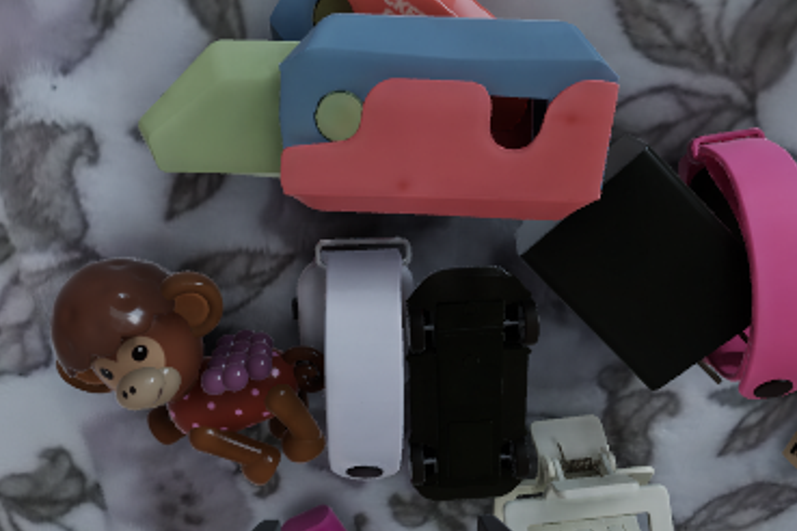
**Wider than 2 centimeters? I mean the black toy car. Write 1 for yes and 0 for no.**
1

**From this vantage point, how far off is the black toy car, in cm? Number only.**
18.2

